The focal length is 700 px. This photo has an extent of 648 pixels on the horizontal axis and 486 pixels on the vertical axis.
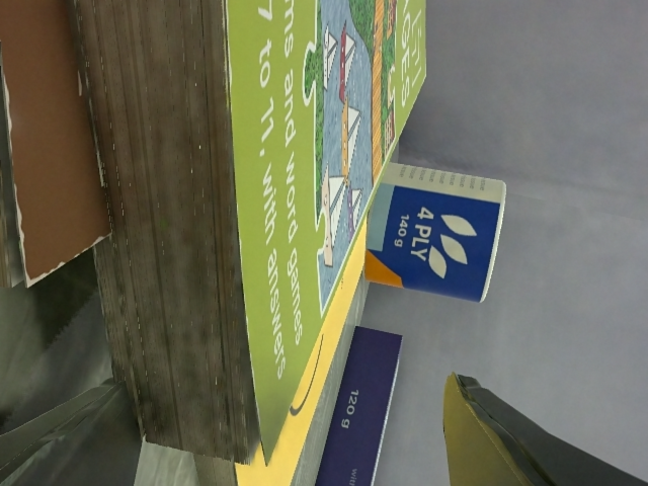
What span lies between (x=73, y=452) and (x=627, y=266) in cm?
66.1

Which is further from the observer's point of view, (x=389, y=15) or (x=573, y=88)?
(x=573, y=88)

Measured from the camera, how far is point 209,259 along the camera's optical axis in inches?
4.25

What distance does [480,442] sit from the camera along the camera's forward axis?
0.376 feet

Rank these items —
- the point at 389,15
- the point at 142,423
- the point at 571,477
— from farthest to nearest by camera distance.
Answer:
the point at 389,15 → the point at 142,423 → the point at 571,477

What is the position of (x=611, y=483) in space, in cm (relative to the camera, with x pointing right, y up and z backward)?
(3.5, -2.9, -8.5)

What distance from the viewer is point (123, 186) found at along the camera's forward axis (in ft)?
0.341

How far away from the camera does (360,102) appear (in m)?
0.181

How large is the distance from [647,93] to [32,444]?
21.49 inches

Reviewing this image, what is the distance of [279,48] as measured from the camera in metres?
0.107

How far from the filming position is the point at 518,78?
22.23 inches

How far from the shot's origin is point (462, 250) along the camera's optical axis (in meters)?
0.554

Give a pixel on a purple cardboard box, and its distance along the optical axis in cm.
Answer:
(348,440), 56.8 cm

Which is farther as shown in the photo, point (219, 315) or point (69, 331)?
point (69, 331)

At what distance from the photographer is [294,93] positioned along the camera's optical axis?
0.120 m

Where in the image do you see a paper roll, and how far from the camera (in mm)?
(459, 235), 553 mm

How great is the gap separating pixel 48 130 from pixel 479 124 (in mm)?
579

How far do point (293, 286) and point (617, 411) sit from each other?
0.569 m

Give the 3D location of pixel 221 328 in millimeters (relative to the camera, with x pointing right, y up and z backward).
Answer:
(-17, -14, -117)
